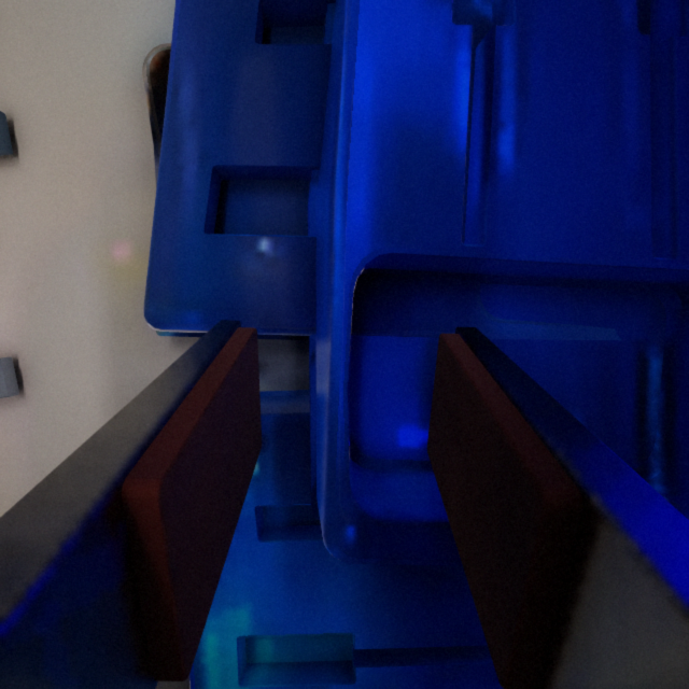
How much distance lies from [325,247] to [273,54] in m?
0.046

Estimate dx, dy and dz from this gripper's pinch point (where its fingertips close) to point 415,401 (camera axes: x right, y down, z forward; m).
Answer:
(0.016, 0.005, 0.025)

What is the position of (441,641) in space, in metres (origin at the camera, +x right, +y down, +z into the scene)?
(0.026, 0.079, 0.115)

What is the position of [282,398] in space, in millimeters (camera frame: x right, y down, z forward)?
(-18, 16, 127)

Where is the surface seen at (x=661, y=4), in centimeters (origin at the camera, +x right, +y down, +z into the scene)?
(6.0, -6.4, 8.2)

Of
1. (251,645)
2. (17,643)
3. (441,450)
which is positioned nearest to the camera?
(17,643)

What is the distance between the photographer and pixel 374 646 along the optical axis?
115mm

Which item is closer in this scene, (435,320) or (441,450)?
(441,450)

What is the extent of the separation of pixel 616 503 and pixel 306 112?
0.094 metres

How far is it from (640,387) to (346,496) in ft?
0.246

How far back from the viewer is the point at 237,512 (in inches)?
2.43

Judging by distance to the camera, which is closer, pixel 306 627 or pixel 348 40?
pixel 348 40

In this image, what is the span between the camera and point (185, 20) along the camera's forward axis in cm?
9.4

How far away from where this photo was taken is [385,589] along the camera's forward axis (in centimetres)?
11.4

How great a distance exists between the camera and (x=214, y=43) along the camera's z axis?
9.4 cm

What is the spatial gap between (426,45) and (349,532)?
8.8 cm

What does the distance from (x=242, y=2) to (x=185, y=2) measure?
1.2cm

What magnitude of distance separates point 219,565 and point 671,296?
0.109 metres

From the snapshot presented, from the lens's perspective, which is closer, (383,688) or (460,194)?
(460,194)

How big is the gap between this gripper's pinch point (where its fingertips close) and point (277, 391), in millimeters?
58

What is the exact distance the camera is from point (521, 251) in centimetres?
7.8

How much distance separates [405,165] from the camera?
0.252ft

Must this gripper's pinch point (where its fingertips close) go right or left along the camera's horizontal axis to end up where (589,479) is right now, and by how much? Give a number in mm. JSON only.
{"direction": "right", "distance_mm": 20}

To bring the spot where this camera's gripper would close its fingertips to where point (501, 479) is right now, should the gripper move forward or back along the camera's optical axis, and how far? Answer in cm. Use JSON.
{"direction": "back", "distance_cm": 3.3}

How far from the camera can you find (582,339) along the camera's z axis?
0.101m

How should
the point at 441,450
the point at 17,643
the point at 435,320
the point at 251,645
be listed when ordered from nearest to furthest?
the point at 17,643
the point at 441,450
the point at 435,320
the point at 251,645

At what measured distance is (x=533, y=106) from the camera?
77 millimetres
